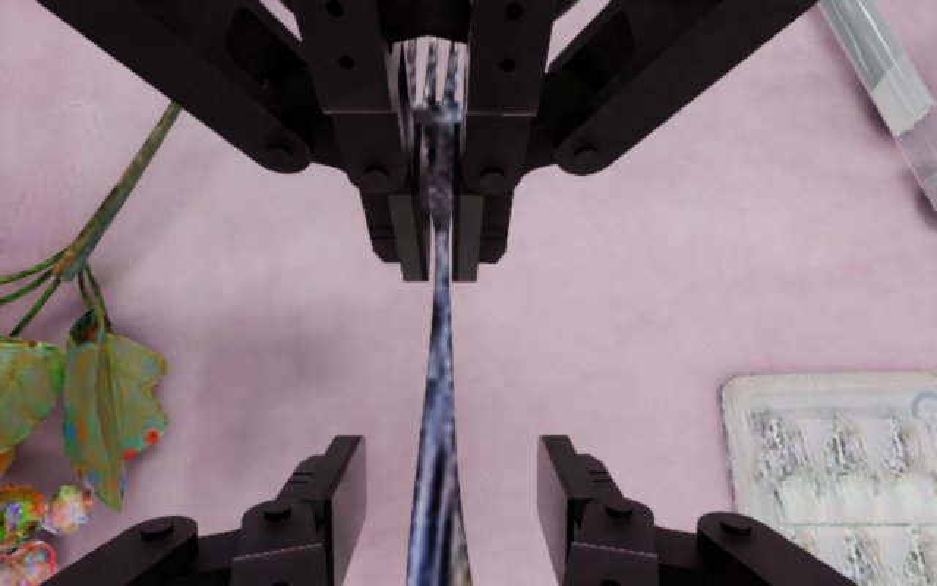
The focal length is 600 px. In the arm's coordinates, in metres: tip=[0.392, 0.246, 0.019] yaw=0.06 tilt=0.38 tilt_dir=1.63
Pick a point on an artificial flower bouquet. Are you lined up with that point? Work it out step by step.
Artificial flower bouquet: at (97, 422)
Spot straight below the gripper: (451, 478)
Gap right in the picture ≈ -0.137 m
Gap up in the picture ≈ 0.018 m
Picture right, in the arm's axes = (cos(yaw), sin(yaw)) = (cos(0.06), sin(0.06)) = (0.998, 0.060)
Picture up, in the arm's axes = (-sin(yaw), cos(yaw)) = (-0.060, 0.998)
Move = gap right × picture right + gap up × picture up = -0.137 × (0.998, 0.060) + 0.018 × (-0.060, 0.998) = (-0.138, 0.010) m
Target = tip + move = (0.392, 0.246) + (-0.138, 0.010) = (0.254, 0.256) m
Distance to move = √((-0.138)² + 0.010²) = 0.138 m
Lined up (within 0.02 m)? 0.138 ≥ 0.02, so no
